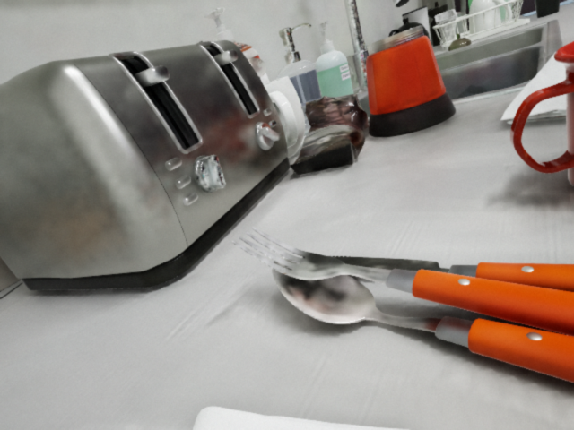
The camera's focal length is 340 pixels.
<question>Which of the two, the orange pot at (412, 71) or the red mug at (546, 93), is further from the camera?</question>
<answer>Measured from the camera, the farther of the orange pot at (412, 71) and the red mug at (546, 93) is the orange pot.</answer>
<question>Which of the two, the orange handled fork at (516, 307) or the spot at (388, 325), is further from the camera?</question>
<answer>Measured from the camera, the farther of the orange handled fork at (516, 307) and the spot at (388, 325) is the spot at (388, 325).</answer>
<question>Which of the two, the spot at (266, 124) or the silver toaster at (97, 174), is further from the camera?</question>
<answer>Measured from the camera, the farther of the spot at (266, 124) and the silver toaster at (97, 174) is the spot at (266, 124).</answer>
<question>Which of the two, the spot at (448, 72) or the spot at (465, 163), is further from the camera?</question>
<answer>Measured from the camera, the farther of the spot at (448, 72) and the spot at (465, 163) is the spot at (448, 72).</answer>
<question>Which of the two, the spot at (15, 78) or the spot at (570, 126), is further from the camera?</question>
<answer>Measured from the camera, the farther of the spot at (15, 78) and the spot at (570, 126) is the spot at (15, 78).</answer>
